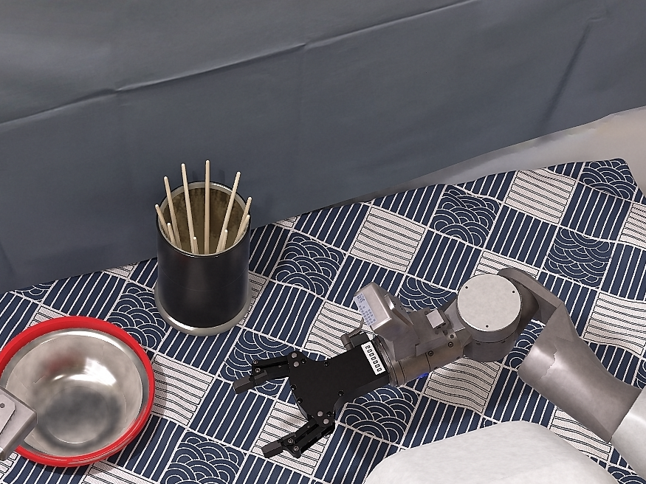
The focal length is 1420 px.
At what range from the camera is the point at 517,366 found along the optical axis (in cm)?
170.9

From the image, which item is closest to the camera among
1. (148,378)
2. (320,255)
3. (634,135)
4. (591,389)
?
(591,389)

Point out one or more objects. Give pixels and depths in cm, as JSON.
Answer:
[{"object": "red bowl", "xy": [55, 324], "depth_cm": 163.4}]

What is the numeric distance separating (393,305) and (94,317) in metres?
0.50

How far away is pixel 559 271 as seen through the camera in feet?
5.88

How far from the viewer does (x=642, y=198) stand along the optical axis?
73.56 inches

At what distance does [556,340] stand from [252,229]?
0.49 meters

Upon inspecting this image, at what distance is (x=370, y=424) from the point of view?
1.65 m

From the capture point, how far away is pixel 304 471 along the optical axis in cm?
160.8

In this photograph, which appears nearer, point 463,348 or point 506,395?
point 463,348

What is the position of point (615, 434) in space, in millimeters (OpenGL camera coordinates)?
(289, -190, -1413)

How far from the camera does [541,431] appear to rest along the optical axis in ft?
3.02

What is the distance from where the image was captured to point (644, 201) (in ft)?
6.12

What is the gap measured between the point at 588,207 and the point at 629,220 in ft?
0.18

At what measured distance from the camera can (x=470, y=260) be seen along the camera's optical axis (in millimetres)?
1791

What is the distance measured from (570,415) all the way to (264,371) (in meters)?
0.31

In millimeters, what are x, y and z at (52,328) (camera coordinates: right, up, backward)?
(-312, -100, -1636)
